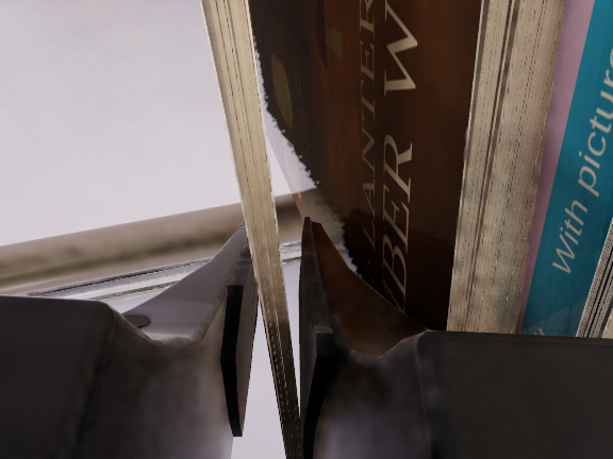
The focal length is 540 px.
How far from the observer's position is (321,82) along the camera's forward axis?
0.421ft

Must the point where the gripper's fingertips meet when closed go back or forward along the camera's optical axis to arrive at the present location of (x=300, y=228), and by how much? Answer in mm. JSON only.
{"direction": "forward", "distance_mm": 129}

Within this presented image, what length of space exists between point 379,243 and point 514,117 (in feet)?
0.149

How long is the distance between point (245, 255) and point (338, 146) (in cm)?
3.4

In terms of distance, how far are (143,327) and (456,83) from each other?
50 mm

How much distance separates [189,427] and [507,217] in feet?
0.162

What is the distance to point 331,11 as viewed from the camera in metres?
0.109

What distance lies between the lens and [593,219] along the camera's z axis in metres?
0.064

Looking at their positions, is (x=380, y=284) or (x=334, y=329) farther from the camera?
(x=380, y=284)

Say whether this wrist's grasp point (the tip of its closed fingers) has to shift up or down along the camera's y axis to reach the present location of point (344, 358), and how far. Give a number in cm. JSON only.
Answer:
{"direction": "down", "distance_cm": 1.9}

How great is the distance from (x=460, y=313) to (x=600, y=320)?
18 millimetres

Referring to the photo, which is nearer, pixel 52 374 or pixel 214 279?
pixel 52 374

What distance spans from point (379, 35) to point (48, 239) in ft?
0.726

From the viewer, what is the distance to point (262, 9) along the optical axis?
0.642 ft

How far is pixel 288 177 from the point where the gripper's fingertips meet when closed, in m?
0.077

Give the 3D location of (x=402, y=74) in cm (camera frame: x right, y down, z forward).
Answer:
(1.4, -2.3, 8.1)

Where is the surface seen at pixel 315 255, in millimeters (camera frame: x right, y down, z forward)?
(2, 5, 114)

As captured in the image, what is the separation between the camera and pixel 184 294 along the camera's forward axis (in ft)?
0.292

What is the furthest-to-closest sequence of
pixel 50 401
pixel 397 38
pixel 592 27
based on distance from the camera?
pixel 397 38, pixel 592 27, pixel 50 401

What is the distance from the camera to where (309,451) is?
114 mm

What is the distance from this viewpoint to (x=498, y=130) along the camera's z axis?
0.067 m

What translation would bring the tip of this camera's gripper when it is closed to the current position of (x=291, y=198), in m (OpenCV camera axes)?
(-0.001, -0.013, 0.131)

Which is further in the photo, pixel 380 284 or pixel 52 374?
pixel 380 284

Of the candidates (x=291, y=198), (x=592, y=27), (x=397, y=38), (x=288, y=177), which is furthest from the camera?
(x=291, y=198)

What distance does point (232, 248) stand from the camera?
11.9cm

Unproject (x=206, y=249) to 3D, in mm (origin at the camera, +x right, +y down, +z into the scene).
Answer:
(-49, 10, 265)

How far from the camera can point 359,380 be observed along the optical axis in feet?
0.181
